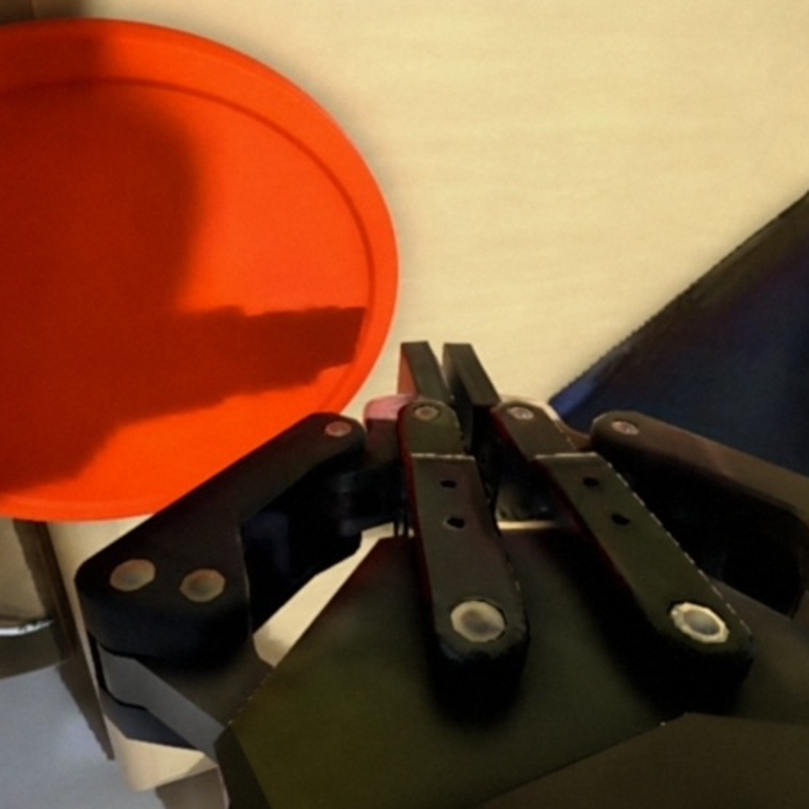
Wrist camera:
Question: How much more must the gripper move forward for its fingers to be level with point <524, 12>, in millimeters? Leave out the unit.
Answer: 26

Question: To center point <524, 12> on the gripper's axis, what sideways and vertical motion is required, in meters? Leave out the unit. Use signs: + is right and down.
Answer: +0.021, -0.087

